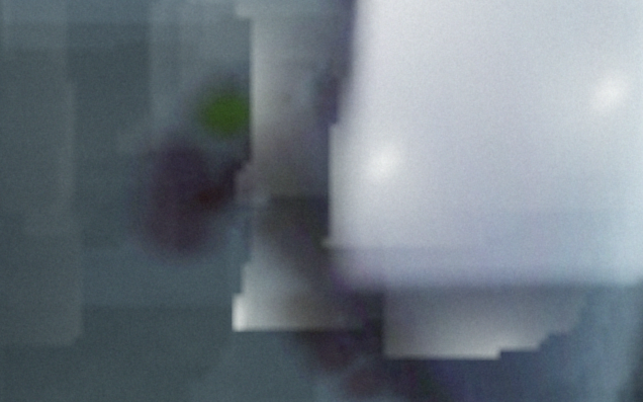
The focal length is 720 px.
- range to the point at column 301, row 359: 0.060 m
- the point at column 53, row 246 depth estimate: 0.055 m
- the point at column 387, row 378 depth (from camera): 0.061 m
- camera range to the point at column 297, row 369: 0.060 m
- the point at column 421, row 349 range from camera: 0.060 m
